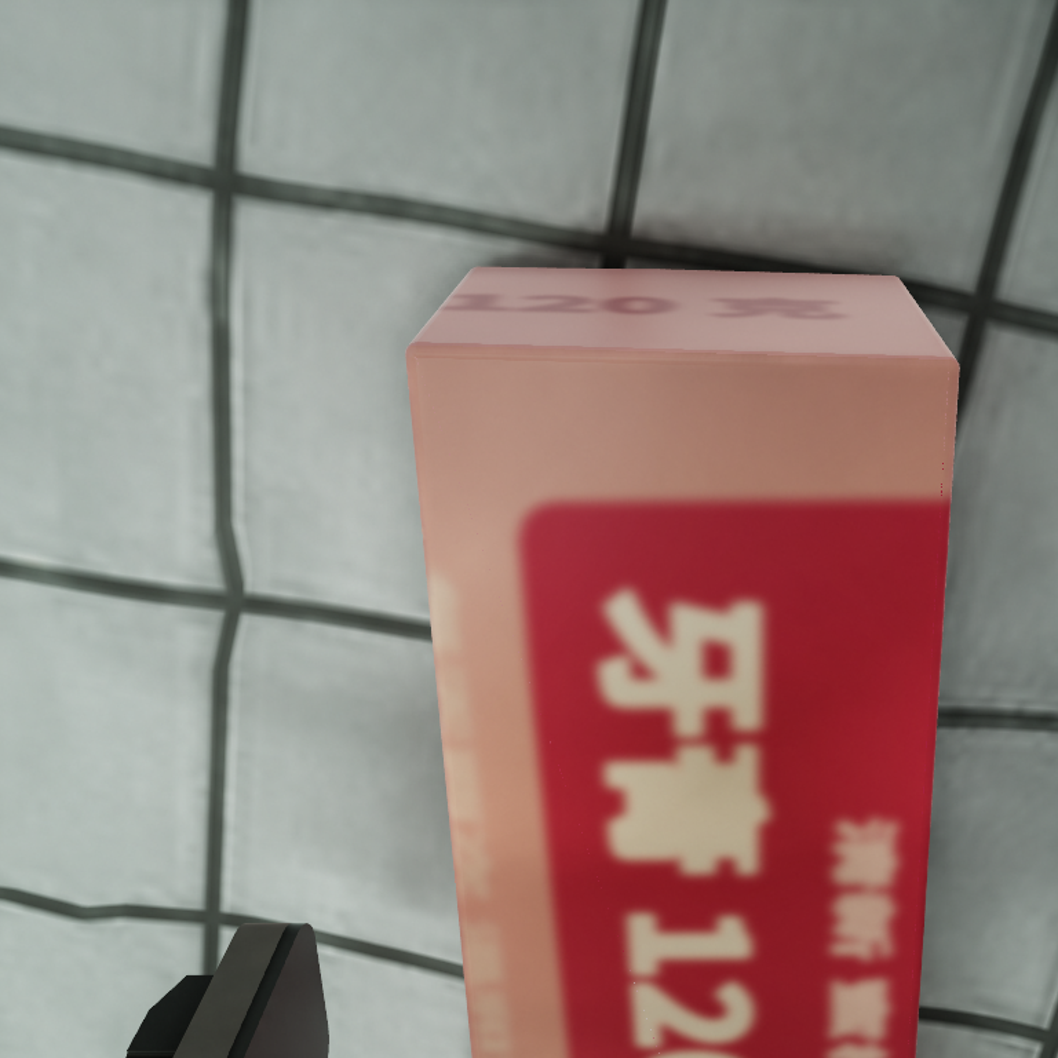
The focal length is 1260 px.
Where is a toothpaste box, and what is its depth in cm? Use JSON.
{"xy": [677, 568], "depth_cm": 10.7}
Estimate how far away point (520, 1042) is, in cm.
12.8
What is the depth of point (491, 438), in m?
0.103
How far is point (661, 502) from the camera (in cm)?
10.5
